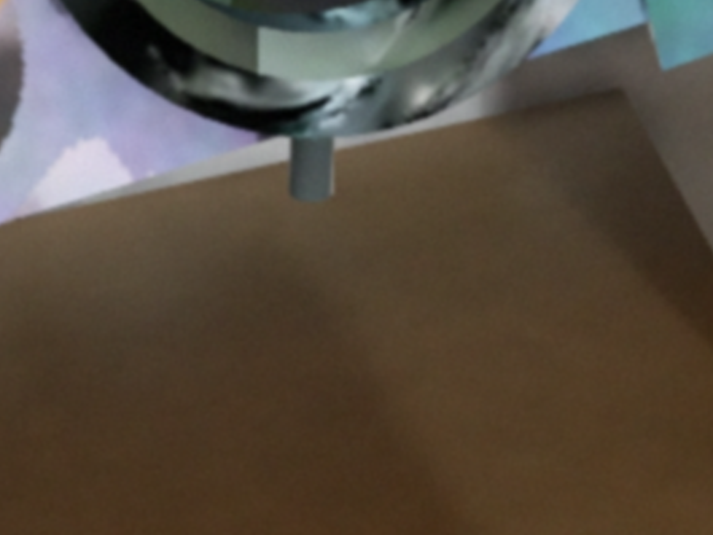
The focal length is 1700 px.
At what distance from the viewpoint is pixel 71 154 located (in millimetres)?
196

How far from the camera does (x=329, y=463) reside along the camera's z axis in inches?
9.24

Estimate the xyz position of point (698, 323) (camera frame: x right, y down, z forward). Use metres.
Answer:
(0.049, 0.008, 0.247)

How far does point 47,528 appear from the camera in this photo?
23.4 cm

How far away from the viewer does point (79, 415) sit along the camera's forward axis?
25.8 centimetres

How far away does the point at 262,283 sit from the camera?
0.282 meters

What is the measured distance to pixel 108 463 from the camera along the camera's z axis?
245 millimetres

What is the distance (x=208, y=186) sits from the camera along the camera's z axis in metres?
0.319

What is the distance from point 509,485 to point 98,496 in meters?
0.059

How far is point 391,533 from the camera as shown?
0.219 metres

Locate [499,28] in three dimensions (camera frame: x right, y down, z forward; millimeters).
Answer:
(14, -24, 172)

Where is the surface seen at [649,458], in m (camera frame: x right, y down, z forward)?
(0.038, 0.025, 0.222)

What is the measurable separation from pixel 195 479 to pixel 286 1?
0.267ft

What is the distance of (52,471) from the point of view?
246 millimetres
